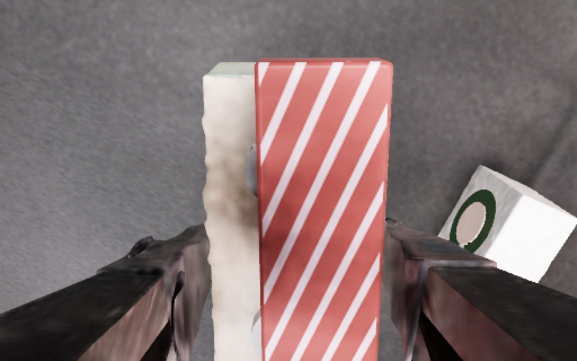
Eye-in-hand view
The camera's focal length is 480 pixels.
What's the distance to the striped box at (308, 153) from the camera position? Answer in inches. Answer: Measured from the camera, the striped box at (308, 153) is 3.1 in away.
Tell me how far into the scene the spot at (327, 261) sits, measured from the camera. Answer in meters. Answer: From the viewpoint of this photo, the spot at (327, 261) is 0.085 m away.
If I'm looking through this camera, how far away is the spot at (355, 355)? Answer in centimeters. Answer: The estimated depth of the spot at (355, 355) from the camera is 9.0 cm.
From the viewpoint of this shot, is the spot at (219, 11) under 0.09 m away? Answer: no
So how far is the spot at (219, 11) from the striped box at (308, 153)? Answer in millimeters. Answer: A string stretched from the spot at (219, 11) to the striped box at (308, 153) would measure 105 mm.
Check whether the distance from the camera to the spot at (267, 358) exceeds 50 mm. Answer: yes
